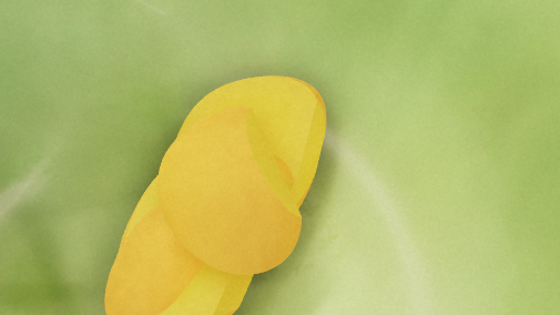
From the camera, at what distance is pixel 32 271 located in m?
0.090

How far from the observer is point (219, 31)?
113mm

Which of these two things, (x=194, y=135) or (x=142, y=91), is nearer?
(x=194, y=135)

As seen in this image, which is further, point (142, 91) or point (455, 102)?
point (142, 91)

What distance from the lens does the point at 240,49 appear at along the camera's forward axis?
11.5cm

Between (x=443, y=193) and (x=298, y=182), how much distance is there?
0.035 meters

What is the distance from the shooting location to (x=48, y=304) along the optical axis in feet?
0.283

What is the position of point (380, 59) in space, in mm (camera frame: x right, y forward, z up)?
(27, 99, 26)

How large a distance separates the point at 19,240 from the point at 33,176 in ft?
0.056

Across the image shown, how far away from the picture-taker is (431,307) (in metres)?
0.077

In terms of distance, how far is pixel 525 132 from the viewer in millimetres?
70

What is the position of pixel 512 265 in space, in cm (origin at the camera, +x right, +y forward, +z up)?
(4.2, 6.7, -2.0)

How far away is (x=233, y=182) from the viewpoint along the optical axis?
0.273 ft

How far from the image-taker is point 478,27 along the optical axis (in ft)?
0.254

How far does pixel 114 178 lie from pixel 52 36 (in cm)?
4.1

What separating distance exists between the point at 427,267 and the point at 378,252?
1.3 centimetres
